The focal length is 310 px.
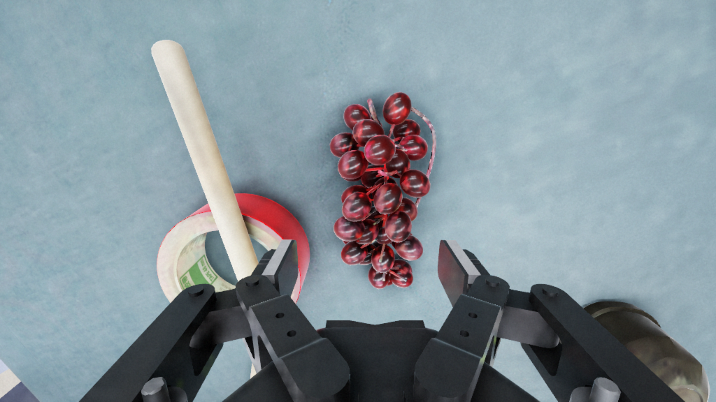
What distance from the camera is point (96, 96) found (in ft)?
0.733

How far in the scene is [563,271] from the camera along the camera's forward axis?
0.264 m

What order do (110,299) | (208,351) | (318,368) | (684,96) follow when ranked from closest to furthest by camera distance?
1. (318,368)
2. (208,351)
3. (684,96)
4. (110,299)

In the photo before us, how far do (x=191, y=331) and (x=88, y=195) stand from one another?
23.0 cm

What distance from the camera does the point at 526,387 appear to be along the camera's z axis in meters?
0.304

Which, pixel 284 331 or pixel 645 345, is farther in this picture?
pixel 645 345

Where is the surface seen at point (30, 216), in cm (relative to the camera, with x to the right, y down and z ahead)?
(-27.1, 1.2, 25.3)

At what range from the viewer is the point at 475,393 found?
7.2 centimetres

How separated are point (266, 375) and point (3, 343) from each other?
1.296 feet

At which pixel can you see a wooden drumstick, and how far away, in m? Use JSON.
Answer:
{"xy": [219, 185], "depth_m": 0.185}

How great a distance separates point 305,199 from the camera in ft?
0.807

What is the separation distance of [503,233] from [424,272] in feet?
0.240

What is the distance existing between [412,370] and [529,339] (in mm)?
58

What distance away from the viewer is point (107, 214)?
0.252 metres

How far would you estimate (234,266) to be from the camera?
201 millimetres

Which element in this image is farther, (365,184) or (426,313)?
(426,313)

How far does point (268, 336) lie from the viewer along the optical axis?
0.268 ft

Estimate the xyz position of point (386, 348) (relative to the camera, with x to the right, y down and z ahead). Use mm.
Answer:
(8, 41, 85)
